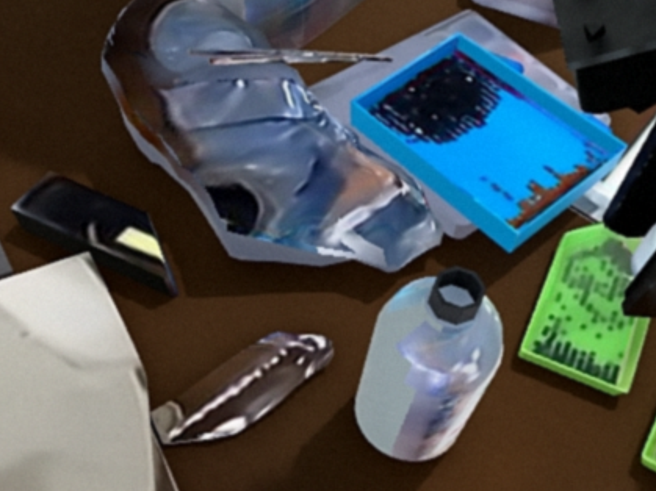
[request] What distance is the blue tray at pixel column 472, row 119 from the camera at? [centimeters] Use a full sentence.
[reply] Along the camera's viewing axis, the blue tray at pixel column 472, row 119 is 41.4 centimeters out.
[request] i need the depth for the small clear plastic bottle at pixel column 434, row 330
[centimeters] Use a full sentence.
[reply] In camera coordinates, the small clear plastic bottle at pixel column 434, row 330 has a depth of 26.5 centimeters.
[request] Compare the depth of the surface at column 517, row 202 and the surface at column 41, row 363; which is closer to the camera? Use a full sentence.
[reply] Checking the surface at column 517, row 202 against the surface at column 41, row 363, the one with less depth is the surface at column 41, row 363.
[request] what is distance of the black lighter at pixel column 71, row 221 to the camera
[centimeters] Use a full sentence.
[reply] The depth of the black lighter at pixel column 71, row 221 is 36.7 centimeters.
